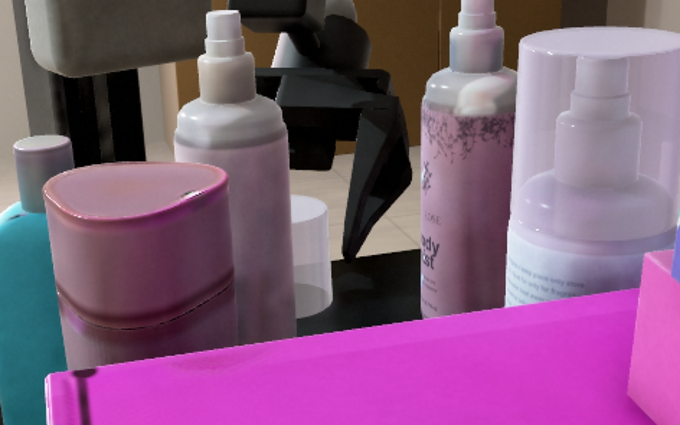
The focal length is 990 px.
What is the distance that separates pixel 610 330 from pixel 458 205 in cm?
22.1

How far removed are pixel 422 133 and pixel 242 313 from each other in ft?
0.417

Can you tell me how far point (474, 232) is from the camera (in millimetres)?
486

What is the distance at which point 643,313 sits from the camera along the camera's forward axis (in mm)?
225

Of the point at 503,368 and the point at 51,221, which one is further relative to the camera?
the point at 51,221

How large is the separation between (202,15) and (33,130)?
27.3cm

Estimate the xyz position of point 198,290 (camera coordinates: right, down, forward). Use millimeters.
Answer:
(-42, 23, 292)

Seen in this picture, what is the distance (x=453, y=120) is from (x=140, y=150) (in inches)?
26.28

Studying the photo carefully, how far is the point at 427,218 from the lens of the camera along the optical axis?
0.500 metres

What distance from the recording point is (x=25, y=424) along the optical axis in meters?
0.378

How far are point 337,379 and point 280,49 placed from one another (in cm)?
37.4

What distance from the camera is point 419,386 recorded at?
0.785 ft

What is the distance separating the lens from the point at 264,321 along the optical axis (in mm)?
454

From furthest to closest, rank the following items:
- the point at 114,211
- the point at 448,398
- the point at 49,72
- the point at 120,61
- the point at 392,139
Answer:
the point at 49,72 > the point at 120,61 > the point at 392,139 > the point at 114,211 > the point at 448,398

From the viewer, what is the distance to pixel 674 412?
21.7cm

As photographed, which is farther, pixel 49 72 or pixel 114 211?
pixel 49 72

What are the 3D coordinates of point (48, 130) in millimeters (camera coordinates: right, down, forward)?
(-316, -89, 1055)

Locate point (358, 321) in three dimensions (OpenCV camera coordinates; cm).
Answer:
(0.9, 5.8, 53.0)

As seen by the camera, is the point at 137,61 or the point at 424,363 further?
the point at 137,61

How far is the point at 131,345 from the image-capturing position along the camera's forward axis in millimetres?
281

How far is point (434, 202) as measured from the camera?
0.492m

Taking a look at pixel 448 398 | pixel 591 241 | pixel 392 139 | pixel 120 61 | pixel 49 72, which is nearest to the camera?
pixel 448 398

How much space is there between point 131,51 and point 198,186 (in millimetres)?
660
